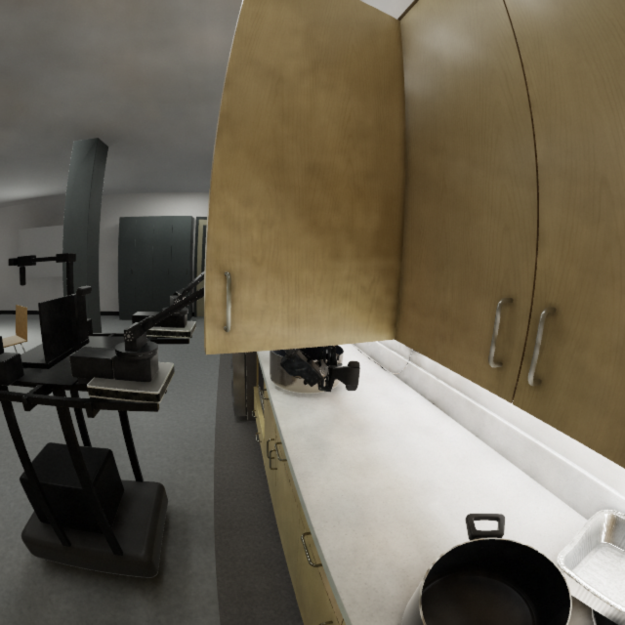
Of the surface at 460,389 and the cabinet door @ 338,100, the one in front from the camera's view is the cabinet door @ 338,100.
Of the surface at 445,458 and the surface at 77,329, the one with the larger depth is the surface at 77,329.
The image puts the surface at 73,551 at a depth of 29 in.
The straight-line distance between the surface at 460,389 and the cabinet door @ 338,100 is 37 in.
